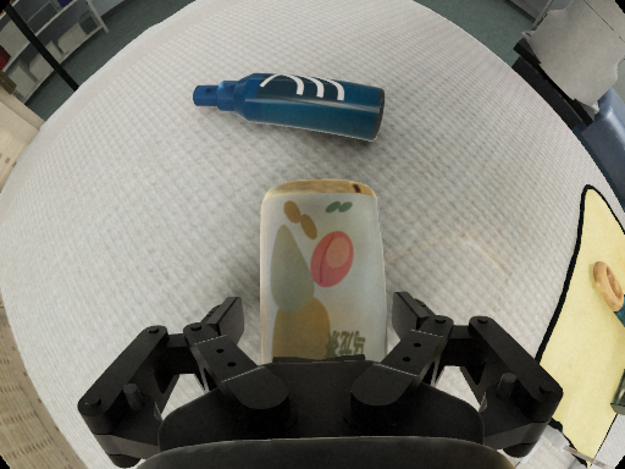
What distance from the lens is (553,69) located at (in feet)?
0.701

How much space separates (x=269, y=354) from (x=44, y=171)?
349mm

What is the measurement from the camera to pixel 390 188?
0.187 m

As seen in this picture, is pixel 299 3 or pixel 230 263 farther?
pixel 299 3

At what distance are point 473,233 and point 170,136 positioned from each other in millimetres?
266

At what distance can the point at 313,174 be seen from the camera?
189 millimetres

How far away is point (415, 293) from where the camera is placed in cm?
16.8

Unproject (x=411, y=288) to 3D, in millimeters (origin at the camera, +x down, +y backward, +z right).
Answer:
(37, -169, 68)

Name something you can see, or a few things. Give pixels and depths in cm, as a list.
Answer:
- lint roller [604,274]: 14.6 cm
- blue bottle [243,99]: 16.6 cm

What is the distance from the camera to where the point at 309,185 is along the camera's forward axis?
120mm

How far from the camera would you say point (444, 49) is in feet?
0.764

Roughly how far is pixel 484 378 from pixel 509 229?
16.1 centimetres

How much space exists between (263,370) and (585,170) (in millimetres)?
404

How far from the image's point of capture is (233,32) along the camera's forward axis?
0.776 ft

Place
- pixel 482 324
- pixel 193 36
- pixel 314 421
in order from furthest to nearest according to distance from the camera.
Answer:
pixel 193 36 > pixel 482 324 > pixel 314 421

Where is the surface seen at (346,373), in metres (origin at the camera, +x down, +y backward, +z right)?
(0.041, -0.071, 0.010)

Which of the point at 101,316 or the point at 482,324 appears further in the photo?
the point at 101,316

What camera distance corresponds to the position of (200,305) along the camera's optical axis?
0.544 feet
